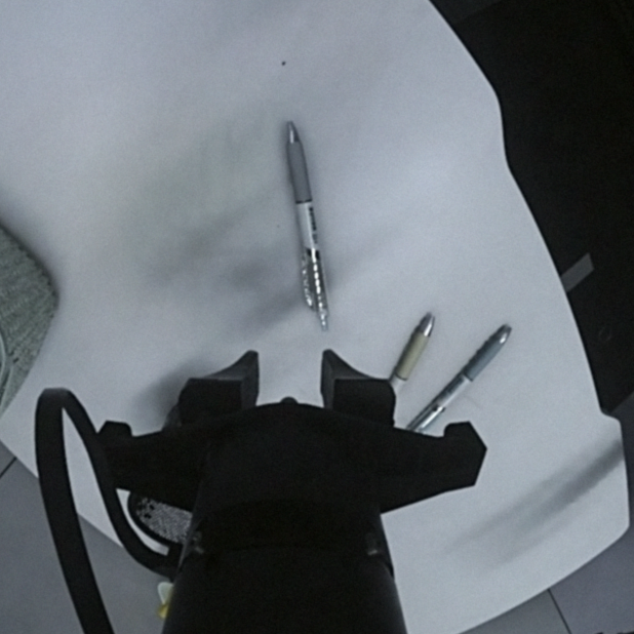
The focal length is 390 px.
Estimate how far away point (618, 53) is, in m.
0.242
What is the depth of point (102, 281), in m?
0.278
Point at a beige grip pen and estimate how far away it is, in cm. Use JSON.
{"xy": [404, 368], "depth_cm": 28.6}
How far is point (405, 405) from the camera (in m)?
0.308
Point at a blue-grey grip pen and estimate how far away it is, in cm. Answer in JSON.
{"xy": [493, 345], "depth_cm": 28.2}
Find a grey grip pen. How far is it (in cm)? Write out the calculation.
Location: (310, 222)
Edge pixels: (289, 121), (322, 332)
Size in the image = sqrt((322 - 289)**2 + (332 - 121)**2) = 214 px
True size ~ 15.0 cm
Depth = focal length * true size / size in the image = 390 * 15.0 / 214 = 27.3 cm
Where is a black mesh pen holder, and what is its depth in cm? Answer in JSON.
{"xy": [131, 507], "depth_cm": 21.4}
